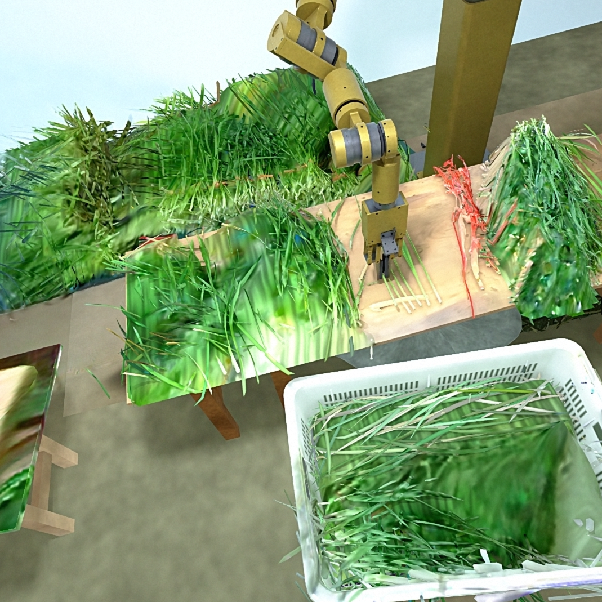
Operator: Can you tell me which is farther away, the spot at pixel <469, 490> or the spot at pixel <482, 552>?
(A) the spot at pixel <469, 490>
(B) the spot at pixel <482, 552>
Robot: (A)
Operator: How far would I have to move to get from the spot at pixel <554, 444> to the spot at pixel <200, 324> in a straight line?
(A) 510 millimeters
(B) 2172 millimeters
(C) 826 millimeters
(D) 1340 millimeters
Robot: (C)
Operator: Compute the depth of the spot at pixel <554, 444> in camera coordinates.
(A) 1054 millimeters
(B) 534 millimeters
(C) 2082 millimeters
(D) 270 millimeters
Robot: (A)
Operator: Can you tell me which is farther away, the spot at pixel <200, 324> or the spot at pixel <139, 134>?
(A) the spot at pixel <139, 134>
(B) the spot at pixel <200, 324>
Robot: (A)
